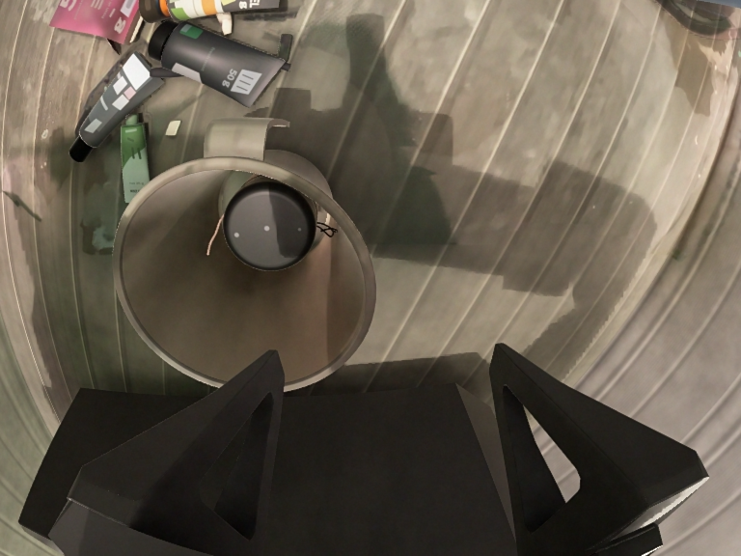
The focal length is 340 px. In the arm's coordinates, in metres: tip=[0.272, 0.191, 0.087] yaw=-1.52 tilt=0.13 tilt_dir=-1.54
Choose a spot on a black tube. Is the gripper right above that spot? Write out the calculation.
Black tube: pixel (241, 68)
Going straight down, the gripper lands at: (368, 278)
Error right in the picture: about -0.076 m
Error up in the picture: about 0.117 m
Picture right, in the arm's axes = (cos(yaw), sin(yaw)) = (cos(-1.52), sin(-1.52)) = (0.051, -0.999)
Picture up, in the arm's axes = (-sin(yaw), cos(yaw)) = (0.999, 0.051)
Move = error right * picture right + error up * picture up = -0.076 * (0.051, -0.999) + 0.117 * (0.999, 0.051) = (0.113, 0.082) m
New position = tip + move = (0.272, 0.191) + (0.113, 0.082) = (0.385, 0.273) m
Length of the move = sqrt(0.113^2 + 0.082^2) = 0.140 m
Lined up (within 0.02 m)? 0.140 >= 0.02, so no
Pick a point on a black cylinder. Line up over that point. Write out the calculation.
Black cylinder: pixel (266, 231)
Going straight down, the gripper lands at: (368, 278)
Error right in the picture: about -0.060 m
Error up in the picture: about 0.002 m
Picture right, in the arm's axes = (cos(yaw), sin(yaw)) = (cos(-1.52), sin(-1.52)) = (0.051, -0.999)
Picture up, in the arm's axes = (-sin(yaw), cos(yaw)) = (0.999, 0.051)
Move = error right * picture right + error up * picture up = -0.060 * (0.051, -0.999) + 0.002 * (0.999, 0.051) = (-0.001, 0.060) m
New position = tip + move = (0.272, 0.191) + (-0.001, 0.060) = (0.271, 0.251) m
Length of the move = sqrt((-0.001)^2 + 0.060^2) = 0.060 m
Lined up already (within 0.02 m)? 0.060 >= 0.02, so no
